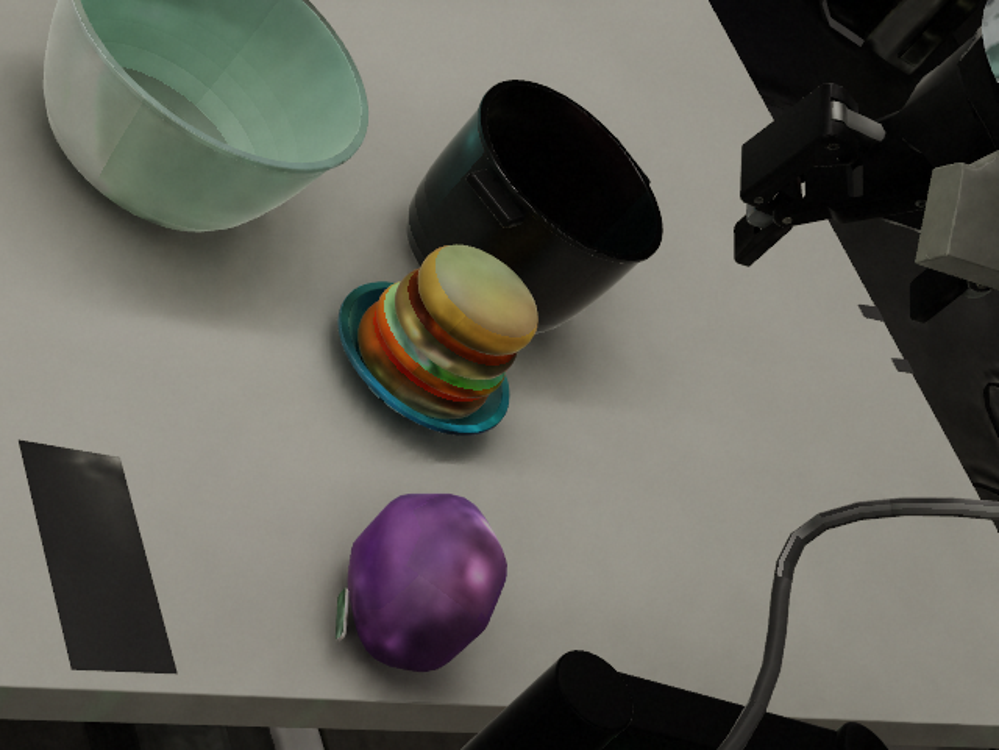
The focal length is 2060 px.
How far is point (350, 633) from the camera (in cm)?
87.3
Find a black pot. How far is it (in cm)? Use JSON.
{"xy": [565, 175], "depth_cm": 112.3}
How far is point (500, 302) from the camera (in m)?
0.970
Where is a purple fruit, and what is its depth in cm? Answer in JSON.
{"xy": [422, 572], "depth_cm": 84.4}
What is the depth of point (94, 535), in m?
0.827
